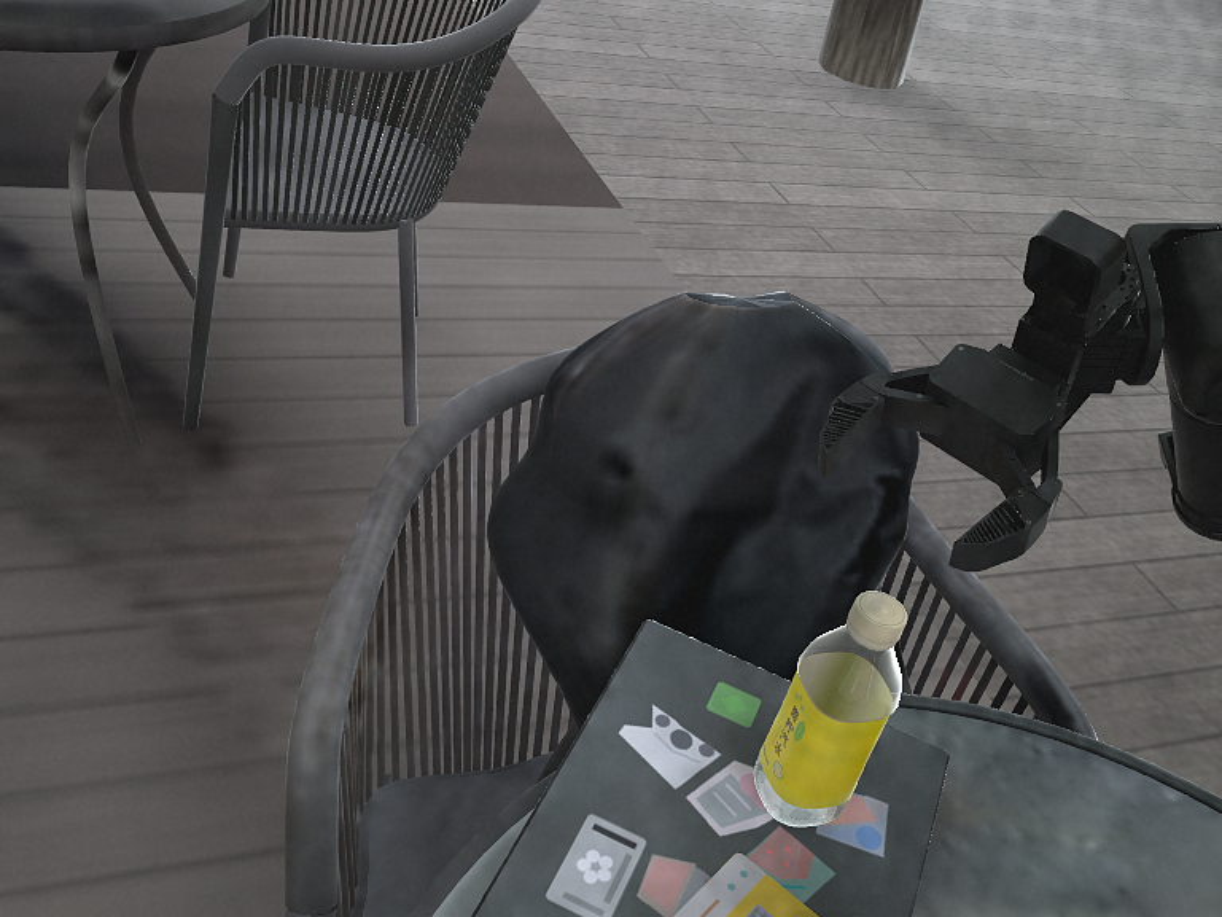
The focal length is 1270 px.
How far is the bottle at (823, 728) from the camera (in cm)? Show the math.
True size ≈ 5.9 cm
Edge pixels: (781, 707), (871, 752)
Apparent size = √((871 − 781)² + (752 − 707)²) = 101 px
Distance from the camera = focal length × true size ÷ apparent size = 1270 × 5.9 ÷ 101 = 74.2 cm
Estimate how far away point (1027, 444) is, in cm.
77.0
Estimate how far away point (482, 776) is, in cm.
120.9
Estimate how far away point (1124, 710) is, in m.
2.12
